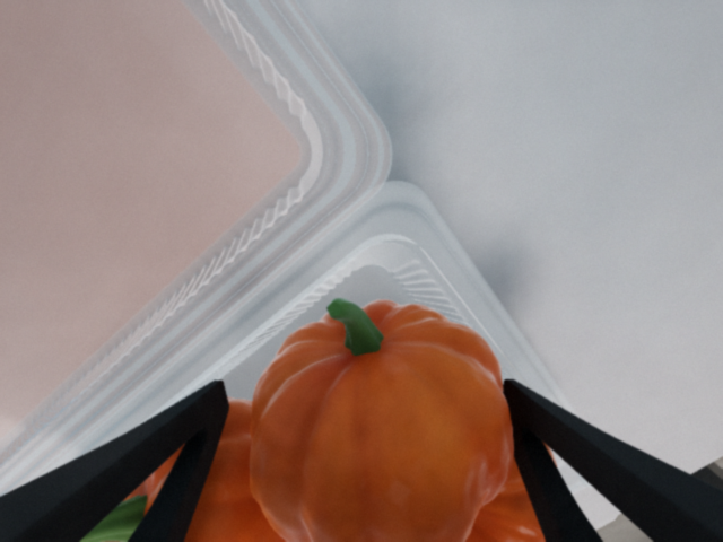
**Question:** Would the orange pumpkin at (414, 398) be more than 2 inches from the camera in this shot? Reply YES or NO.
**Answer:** YES

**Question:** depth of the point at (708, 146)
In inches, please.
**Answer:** The point at (708, 146) sits about 5.1 inches away.

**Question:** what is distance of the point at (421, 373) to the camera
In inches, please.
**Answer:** I'd say 3.1 inches.

